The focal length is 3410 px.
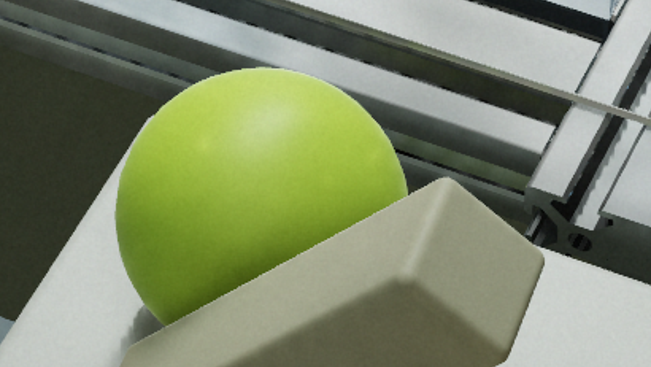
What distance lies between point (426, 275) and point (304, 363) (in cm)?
4.3

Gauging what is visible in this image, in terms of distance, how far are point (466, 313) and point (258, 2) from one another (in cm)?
21.0

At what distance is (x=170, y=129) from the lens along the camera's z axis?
0.767m

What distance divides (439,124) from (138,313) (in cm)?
9.4

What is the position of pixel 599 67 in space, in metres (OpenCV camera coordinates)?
(0.069, -0.029, 0.857)

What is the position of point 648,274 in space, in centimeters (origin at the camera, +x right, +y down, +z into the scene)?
(7.9, 2.2, 83.8)

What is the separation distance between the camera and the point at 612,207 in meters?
0.829

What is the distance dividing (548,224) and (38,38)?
0.477ft

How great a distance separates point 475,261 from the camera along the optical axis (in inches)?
27.16

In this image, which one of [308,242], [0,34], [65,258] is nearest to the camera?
[308,242]

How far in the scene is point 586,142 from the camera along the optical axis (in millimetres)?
842

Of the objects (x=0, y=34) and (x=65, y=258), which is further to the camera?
(x=0, y=34)

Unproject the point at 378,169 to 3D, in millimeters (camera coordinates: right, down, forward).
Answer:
(12, -3, 768)

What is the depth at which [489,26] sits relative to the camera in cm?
86.7

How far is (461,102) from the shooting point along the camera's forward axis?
33.50 inches

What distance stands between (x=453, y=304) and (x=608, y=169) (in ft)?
0.570

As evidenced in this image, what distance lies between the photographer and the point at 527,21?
86.8 cm

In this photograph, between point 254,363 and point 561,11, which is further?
point 561,11

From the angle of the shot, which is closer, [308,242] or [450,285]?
[450,285]

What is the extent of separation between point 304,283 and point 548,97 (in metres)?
0.155

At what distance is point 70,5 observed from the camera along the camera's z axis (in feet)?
2.883

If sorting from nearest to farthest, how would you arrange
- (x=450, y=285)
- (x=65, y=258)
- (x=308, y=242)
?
1. (x=450, y=285)
2. (x=308, y=242)
3. (x=65, y=258)

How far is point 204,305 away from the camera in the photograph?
0.762 metres
